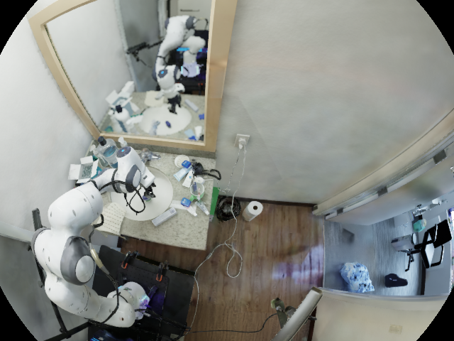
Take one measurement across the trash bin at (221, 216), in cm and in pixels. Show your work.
Actual size: about 24.3 cm
Edge pixels: (215, 211), (240, 205)
Size in the image = sqrt((240 - 215)^2 + (211 - 205)^2) = 26 px
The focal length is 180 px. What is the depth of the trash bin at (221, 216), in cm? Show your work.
Distance = focal length * actual size / size in the image = 180 * 24.3 / 26 = 168.2 cm
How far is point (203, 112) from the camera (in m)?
0.760
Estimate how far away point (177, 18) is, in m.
0.373
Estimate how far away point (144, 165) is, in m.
0.704
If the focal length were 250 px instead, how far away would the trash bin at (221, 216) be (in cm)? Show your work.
Distance = focal length * actual size / size in the image = 250 * 24.3 / 26 = 233.7 cm
